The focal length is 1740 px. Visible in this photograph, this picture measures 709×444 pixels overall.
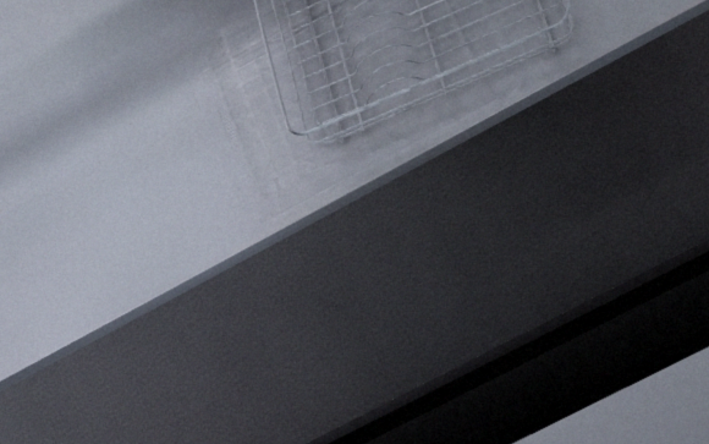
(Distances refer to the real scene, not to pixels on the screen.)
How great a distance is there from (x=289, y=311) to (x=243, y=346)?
0.107 m

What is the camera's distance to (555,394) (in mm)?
2942

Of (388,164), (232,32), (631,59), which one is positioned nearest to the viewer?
(388,164)

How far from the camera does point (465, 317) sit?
120.42 inches

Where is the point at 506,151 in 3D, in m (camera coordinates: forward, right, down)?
(3.152, 0.275, -0.128)

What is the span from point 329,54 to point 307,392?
85.1 cm

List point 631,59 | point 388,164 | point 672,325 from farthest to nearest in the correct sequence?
point 631,59
point 672,325
point 388,164

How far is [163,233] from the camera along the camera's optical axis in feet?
8.064

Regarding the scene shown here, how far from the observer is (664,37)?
3119 mm

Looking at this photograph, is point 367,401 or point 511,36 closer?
point 511,36

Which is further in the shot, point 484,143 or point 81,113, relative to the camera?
point 484,143

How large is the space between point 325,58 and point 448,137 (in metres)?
0.239

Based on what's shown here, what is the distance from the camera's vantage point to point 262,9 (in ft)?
8.336

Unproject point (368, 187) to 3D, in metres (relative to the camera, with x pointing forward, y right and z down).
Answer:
(2.372, 0.019, -0.047)

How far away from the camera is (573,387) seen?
115.53 inches

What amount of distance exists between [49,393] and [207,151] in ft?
3.346

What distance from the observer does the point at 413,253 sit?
3.145m

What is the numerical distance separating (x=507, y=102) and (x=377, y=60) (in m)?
0.212

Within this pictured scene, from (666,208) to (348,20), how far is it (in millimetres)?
795

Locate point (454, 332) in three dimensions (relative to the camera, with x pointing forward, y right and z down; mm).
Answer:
(3056, 175, 193)

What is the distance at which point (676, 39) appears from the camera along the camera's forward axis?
3.108 metres

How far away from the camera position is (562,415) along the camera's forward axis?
9.814 ft

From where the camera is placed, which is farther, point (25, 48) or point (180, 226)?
point (25, 48)
